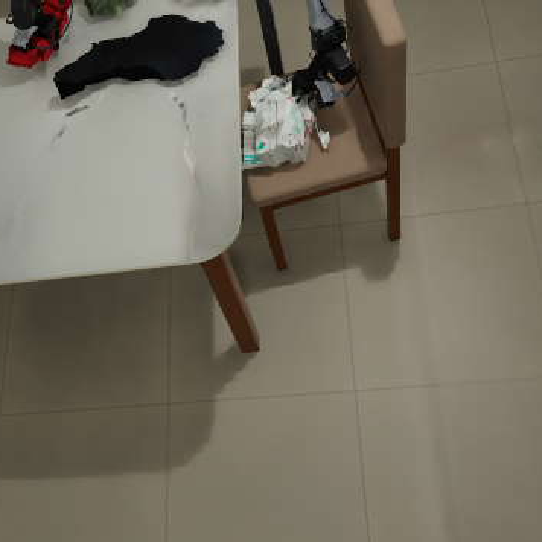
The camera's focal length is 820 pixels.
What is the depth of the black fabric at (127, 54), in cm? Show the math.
Physical span: about 43.2 cm
Opposite edges: (65, 66), (222, 38)
Apparent span = sqrt((222 - 65)^2 + (66 - 38)^2) = 159 px
Depth = focal length * physical span / apparent span = 820 * 43.2 / 159 = 222.8 cm
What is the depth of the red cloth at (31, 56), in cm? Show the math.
Physical span: about 11.7 cm
Opposite edges: (7, 56), (49, 56)
Apparent span = 49 - 7 = 42 px
Depth = focal length * physical span / apparent span = 820 * 11.7 / 42 = 228.4 cm
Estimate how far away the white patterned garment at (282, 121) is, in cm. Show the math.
Physical span: about 22.0 cm
Opposite edges: (242, 121), (316, 121)
Apparent span = 316 - 242 = 74 px
Depth = focal length * physical span / apparent span = 820 * 22.0 / 74 = 243.8 cm
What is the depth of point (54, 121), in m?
2.273
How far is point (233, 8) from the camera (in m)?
2.291
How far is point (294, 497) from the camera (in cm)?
244.6
